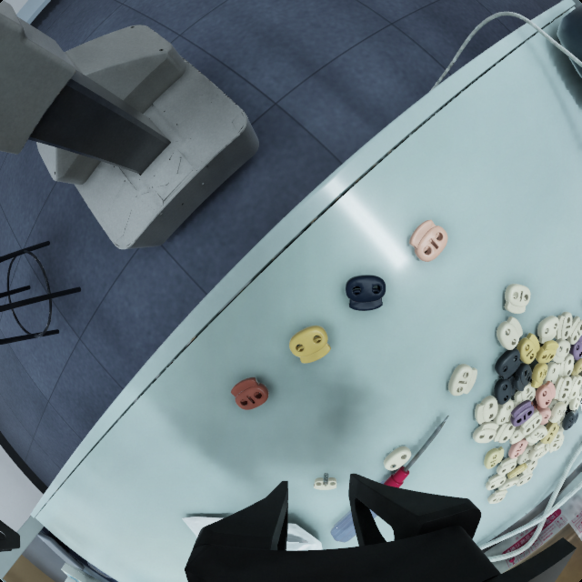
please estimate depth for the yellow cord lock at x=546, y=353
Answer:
Approximately 0.126 metres.
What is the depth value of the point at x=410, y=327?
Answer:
Approximately 0.137 metres.
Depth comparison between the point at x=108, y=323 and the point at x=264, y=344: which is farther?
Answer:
The point at x=108, y=323.
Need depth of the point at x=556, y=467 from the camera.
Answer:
Approximately 0.155 metres.
